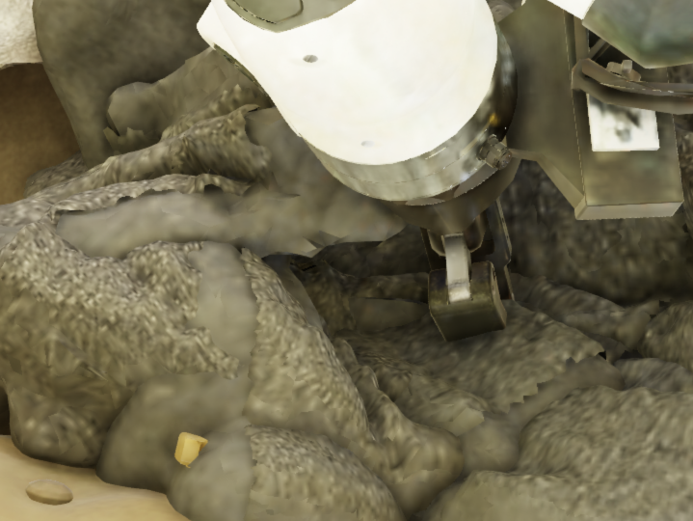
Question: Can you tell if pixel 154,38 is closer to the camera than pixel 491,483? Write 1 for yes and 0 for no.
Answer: 0

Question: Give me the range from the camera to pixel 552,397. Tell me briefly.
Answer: 107.4 centimeters, roughly.

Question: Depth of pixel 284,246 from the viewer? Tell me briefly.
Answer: About 107.3 centimeters.

